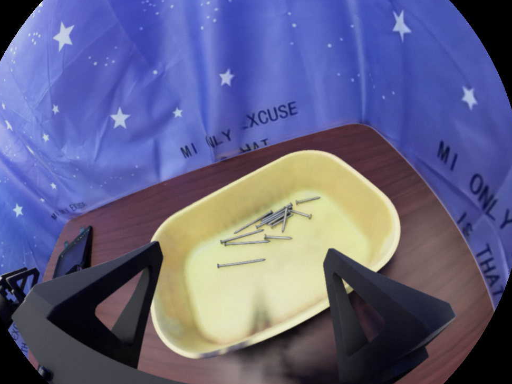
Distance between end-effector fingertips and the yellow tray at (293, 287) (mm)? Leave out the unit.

115

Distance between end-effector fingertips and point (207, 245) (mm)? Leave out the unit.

164

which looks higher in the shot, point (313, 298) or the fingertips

the fingertips

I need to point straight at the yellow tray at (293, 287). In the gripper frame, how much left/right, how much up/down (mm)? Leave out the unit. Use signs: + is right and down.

(51, 93)

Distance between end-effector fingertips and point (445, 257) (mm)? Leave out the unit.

242

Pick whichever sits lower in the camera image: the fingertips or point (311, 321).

point (311, 321)

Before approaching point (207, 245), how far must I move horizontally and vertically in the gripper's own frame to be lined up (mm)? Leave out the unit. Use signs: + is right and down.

(-55, 98)

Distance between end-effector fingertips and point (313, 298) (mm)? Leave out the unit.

120

